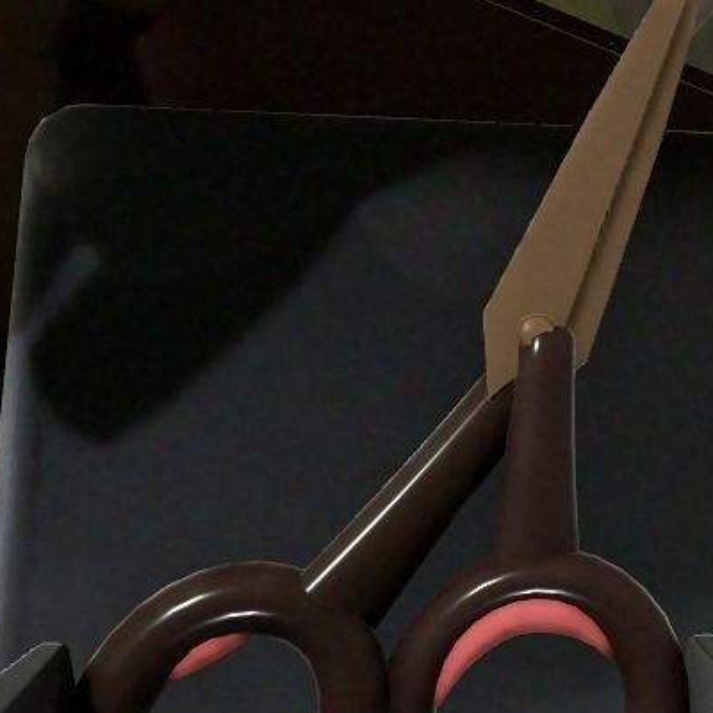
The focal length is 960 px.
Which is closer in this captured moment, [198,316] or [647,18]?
[647,18]

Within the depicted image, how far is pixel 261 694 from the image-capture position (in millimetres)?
173

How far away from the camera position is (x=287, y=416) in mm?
180

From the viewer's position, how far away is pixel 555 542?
0.360ft

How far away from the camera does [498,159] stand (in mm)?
187

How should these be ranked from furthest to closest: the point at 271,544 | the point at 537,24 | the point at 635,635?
1. the point at 537,24
2. the point at 271,544
3. the point at 635,635

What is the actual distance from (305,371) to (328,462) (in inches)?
0.70

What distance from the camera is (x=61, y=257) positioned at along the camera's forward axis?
18.6 centimetres

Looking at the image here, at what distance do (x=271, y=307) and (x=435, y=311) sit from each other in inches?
1.23

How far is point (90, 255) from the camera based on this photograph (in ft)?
0.607

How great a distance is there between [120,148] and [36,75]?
0.079 meters

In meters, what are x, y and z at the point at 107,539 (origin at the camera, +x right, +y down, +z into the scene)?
(-0.045, 0.033, 0.177)

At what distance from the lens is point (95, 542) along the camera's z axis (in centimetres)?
17.7

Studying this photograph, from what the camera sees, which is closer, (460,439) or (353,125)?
(460,439)

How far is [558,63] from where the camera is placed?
268 millimetres

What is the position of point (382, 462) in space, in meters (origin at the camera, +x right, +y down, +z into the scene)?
(0.005, 0.020, 0.179)

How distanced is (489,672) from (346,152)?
4.02 inches
